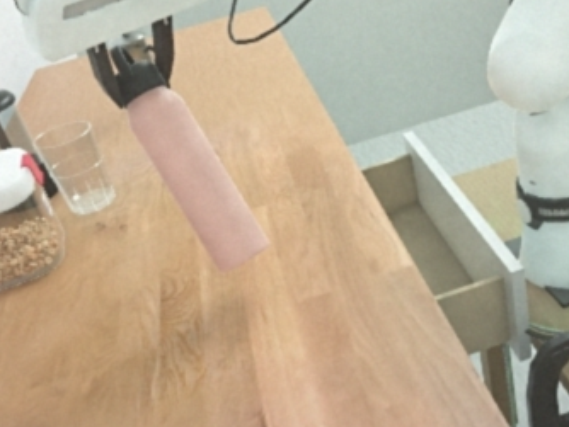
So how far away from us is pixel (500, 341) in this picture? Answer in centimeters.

about 90.0 centimeters

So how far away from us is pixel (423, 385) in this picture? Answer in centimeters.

about 65.6 centimeters

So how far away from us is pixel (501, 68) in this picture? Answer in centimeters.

about 74.2 centimeters

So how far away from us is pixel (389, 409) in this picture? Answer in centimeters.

about 64.3 centimeters

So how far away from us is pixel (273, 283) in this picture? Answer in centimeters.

about 86.1 centimeters

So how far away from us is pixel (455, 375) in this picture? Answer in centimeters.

about 65.6 centimeters

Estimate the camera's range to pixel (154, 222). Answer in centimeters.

about 107.4 centimeters

